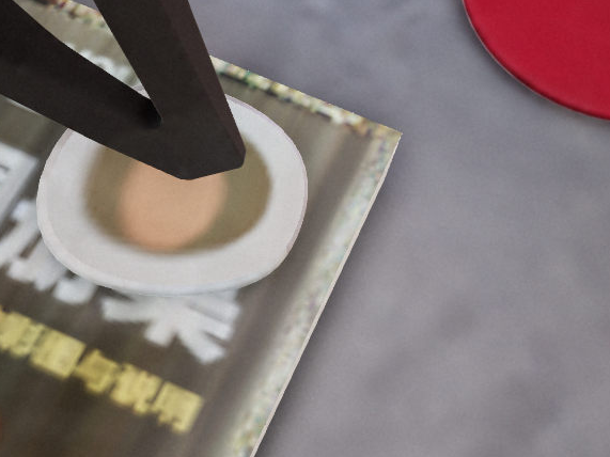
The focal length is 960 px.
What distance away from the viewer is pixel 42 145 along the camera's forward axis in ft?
0.700

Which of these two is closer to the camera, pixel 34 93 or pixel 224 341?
pixel 34 93

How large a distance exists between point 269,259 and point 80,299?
40 millimetres

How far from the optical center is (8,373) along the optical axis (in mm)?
189

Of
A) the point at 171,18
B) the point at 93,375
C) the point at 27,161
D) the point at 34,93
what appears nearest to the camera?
the point at 171,18

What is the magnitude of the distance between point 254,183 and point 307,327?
0.035 meters

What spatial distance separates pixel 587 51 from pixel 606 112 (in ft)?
0.066

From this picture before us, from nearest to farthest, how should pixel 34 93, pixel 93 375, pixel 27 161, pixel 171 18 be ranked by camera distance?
1. pixel 171 18
2. pixel 34 93
3. pixel 93 375
4. pixel 27 161

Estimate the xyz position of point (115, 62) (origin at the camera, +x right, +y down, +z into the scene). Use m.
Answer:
(-0.045, -0.039, 0.225)

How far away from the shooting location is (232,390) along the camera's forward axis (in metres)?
0.192

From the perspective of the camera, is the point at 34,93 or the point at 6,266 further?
the point at 6,266

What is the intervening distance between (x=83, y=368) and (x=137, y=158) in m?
0.052

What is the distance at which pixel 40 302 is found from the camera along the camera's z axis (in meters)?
0.196

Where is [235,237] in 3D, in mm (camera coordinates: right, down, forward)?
(-15, 2, 204)

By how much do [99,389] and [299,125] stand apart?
0.246 ft

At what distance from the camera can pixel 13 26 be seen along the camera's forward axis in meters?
0.146

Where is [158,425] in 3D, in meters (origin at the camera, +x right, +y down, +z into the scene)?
(-0.029, 0.039, 0.187)

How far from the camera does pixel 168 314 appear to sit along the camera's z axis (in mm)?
198

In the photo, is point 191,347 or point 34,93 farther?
point 191,347

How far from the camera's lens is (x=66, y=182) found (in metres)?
0.206

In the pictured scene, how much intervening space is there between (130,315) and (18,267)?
2.6cm

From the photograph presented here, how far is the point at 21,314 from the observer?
0.640ft

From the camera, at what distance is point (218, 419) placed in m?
0.189
